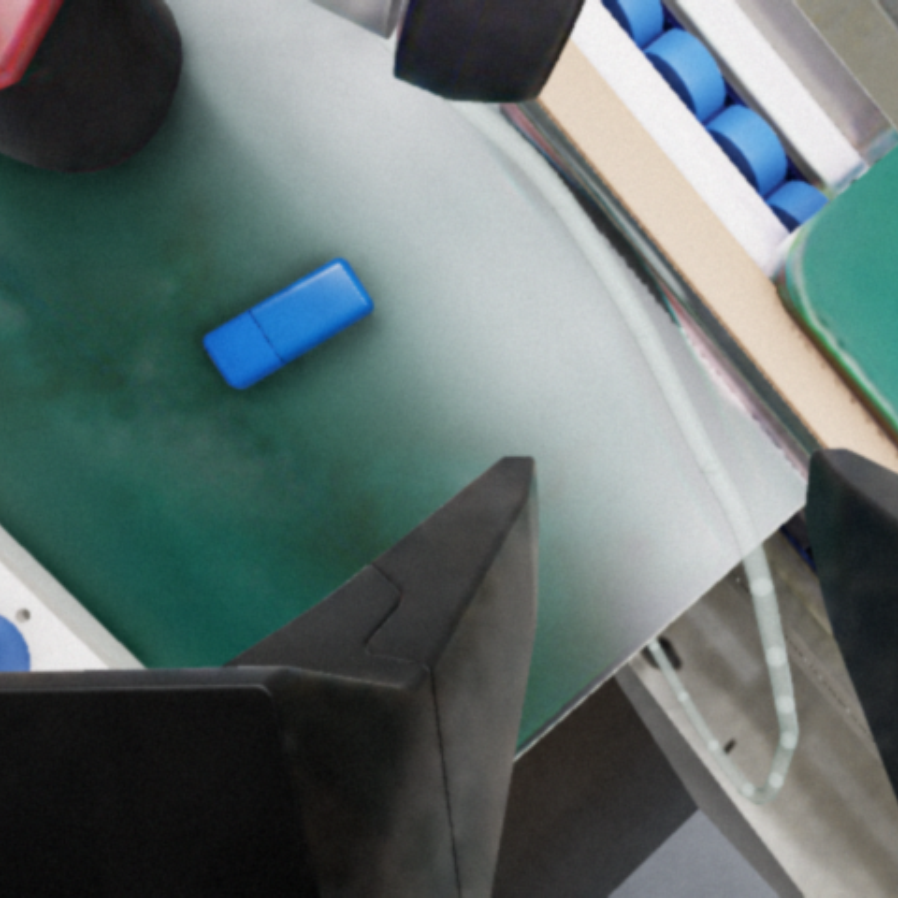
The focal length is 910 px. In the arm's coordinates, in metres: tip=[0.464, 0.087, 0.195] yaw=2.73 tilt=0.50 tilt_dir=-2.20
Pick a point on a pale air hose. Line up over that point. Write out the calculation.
Pale air hose: pixel (547, 180)
Spot straight below the gripper: (542, 475)
Gap right in the image ≈ 0.002 m
Gap up in the image ≈ 0.107 m
Image right, in the arm's axes = (cos(yaw), sin(yaw)) = (cos(2.73), sin(2.73)) = (-0.916, 0.400)
Image up, in the arm's axes = (-sin(yaw), cos(yaw)) = (-0.400, -0.916)
Move = gap right × image right + gap up × image up = 0.002 × (-0.916, 0.400) + 0.107 × (-0.400, -0.916) = (-0.045, -0.097) m
Goal = tip + move = (0.464, 0.087) + (-0.045, -0.097) = (0.419, -0.010) m
Distance to move = √((-0.045)² + (-0.097)²) = 0.107 m
Already lined up (within 0.02 m)? 0.107 ≥ 0.02, so no
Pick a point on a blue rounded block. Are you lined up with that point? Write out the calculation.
Blue rounded block: pixel (311, 309)
Spot straight below the gripper: (542, 475)
Gap right in the image ≈ -0.082 m
Gap up in the image ≈ 0.061 m
Image right, in the arm's axes = (cos(yaw), sin(yaw)) = (cos(2.73), sin(2.73)) = (-0.916, 0.400)
Image up, in the arm's axes = (-sin(yaw), cos(yaw)) = (-0.400, -0.916)
Move = gap right × image right + gap up × image up = -0.082 × (-0.916, 0.400) + 0.061 × (-0.400, -0.916) = (0.051, -0.089) m
Goal = tip + move = (0.464, 0.087) + (0.051, -0.089) = (0.515, -0.002) m
Distance to move = √(0.051² + (-0.089)²) = 0.103 m
Lined up (within 0.02 m)? 0.103 ≥ 0.02, so no
